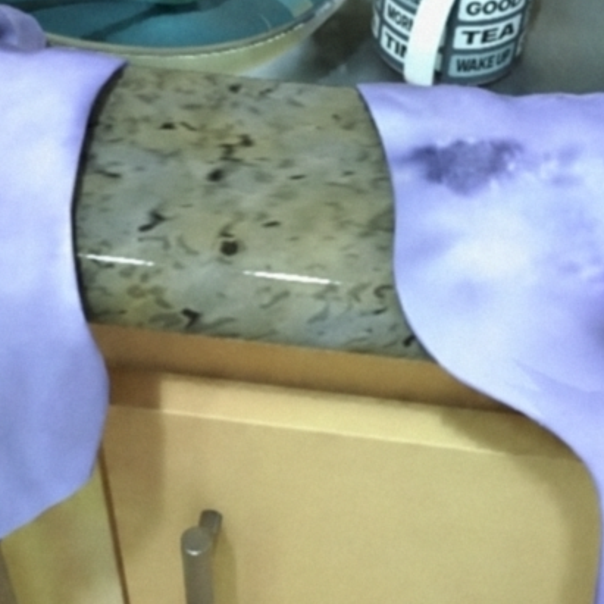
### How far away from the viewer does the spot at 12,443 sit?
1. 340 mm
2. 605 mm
1.

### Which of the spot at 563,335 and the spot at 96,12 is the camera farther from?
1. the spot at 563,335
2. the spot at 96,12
2.

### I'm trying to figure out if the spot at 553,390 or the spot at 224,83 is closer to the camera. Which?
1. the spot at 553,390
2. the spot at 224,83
1.

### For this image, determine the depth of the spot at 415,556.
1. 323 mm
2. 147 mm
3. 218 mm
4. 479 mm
4.

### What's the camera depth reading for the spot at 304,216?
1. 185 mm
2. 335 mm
2.

